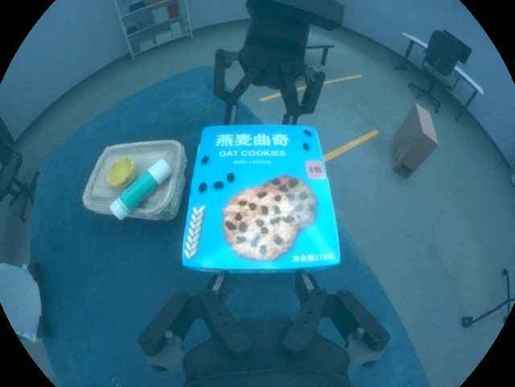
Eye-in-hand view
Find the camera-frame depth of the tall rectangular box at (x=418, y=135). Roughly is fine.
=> Roughly 91 cm
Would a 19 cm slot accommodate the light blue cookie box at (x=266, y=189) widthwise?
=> Yes
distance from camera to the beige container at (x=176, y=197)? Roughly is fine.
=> Roughly 24 cm
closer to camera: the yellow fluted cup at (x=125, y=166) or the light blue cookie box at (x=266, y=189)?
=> The light blue cookie box
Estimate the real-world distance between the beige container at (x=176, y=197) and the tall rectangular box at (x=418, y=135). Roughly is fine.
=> Roughly 140 cm
